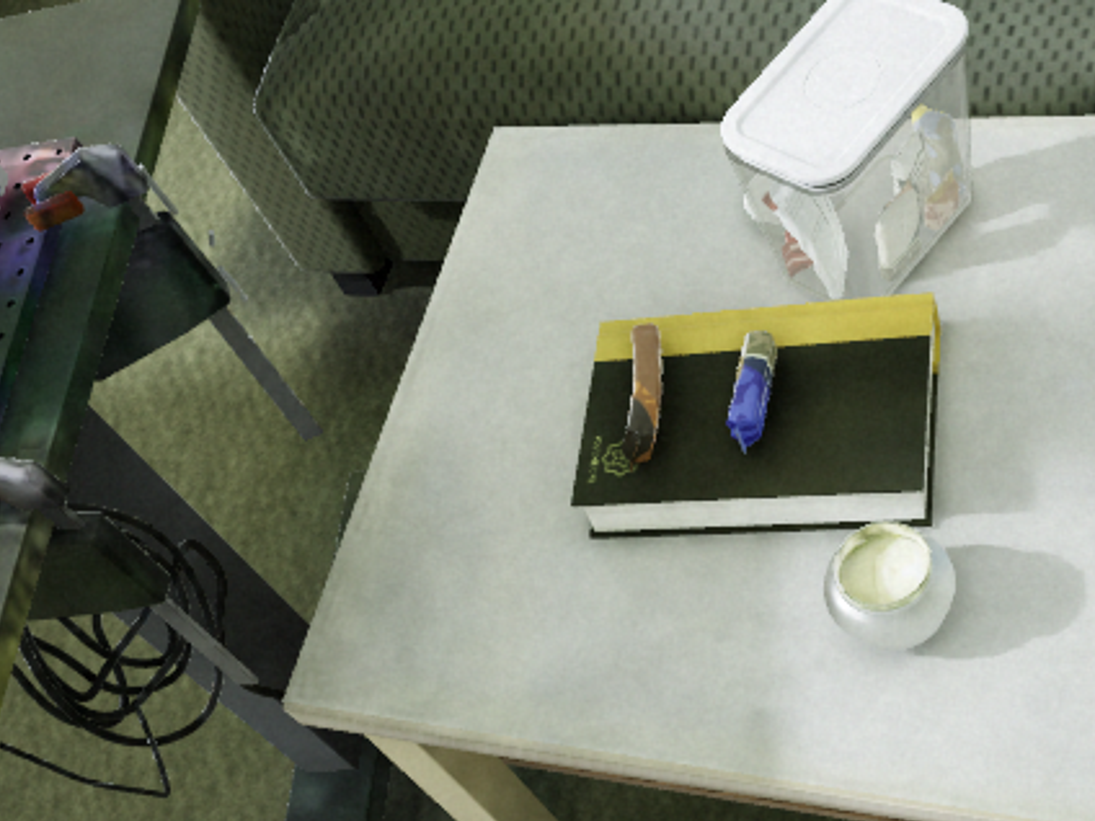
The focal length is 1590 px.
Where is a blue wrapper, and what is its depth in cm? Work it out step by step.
Position in the image: (760, 344)
Edges: (740, 443), (764, 330)
Apparent size = √((764 − 740)² + (443 − 330)²) = 116 px
Actual size ≈ 8.3 cm
Distance = focal length × actual size ÷ apparent size = 1590 × 8.3 ÷ 116 = 113.8 cm
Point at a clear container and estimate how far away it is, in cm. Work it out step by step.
Position in the image: (871, 231)
Edges: (764, 237), (970, 149)
Apparent size = √((970 − 764)² + (237 − 149)²) = 224 px
Actual size ≈ 15.6 cm
Distance = focal length × actual size ÷ apparent size = 1590 × 15.6 ÷ 224 = 110.7 cm
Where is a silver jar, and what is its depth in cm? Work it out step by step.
Position in the image: (889, 561)
Edges: (832, 557), (946, 614)
Apparent size = √((946 − 832)² + (614 − 557)²) = 127 px
Actual size ≈ 7.8 cm
Distance = focal length × actual size ÷ apparent size = 1590 × 7.8 ÷ 127 = 97.7 cm
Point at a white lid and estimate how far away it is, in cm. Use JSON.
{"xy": [897, 50], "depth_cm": 105.6}
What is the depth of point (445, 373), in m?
1.272
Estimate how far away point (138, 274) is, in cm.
108.9
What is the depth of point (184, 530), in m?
1.273
